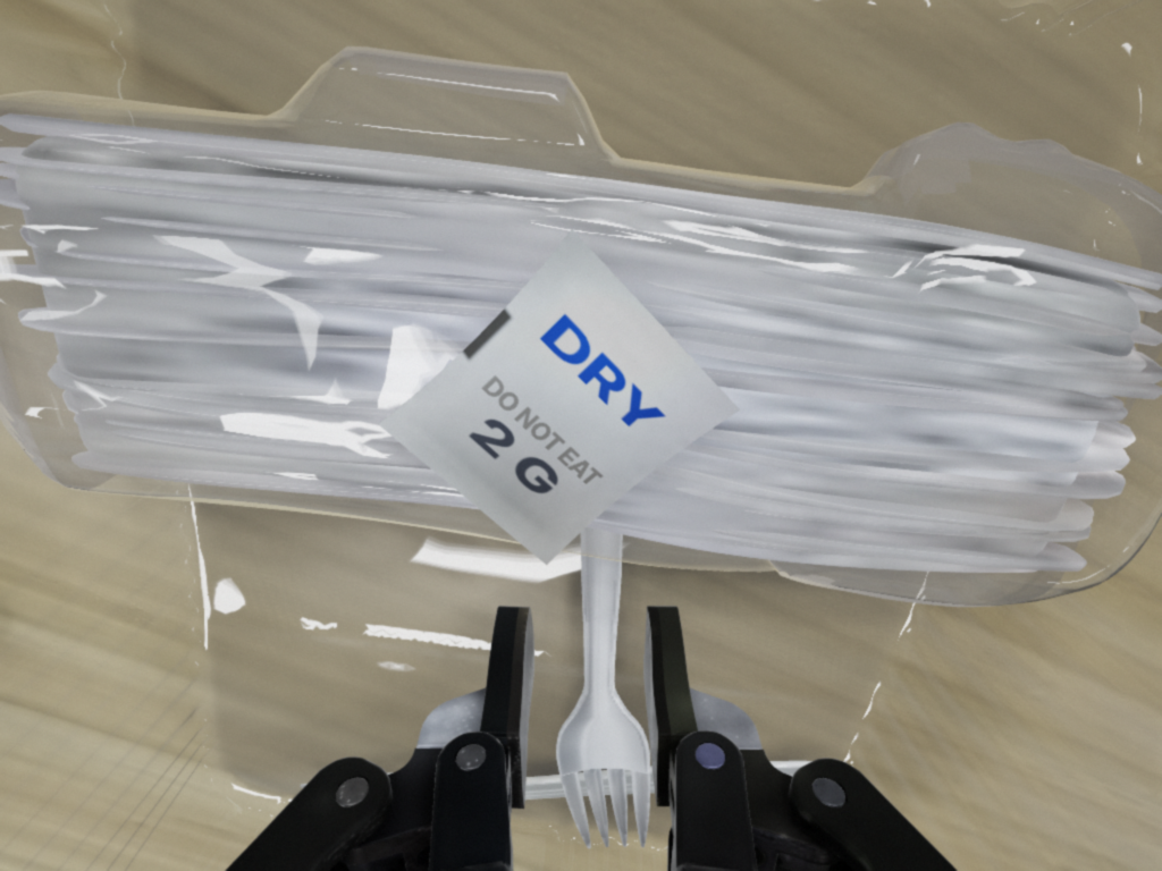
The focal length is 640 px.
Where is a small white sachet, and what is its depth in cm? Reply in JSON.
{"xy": [584, 406], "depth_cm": 10.2}
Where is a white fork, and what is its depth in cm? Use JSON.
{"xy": [594, 716], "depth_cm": 18.2}
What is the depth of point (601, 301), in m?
0.097
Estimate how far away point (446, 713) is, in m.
0.125
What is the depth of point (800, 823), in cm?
10.3
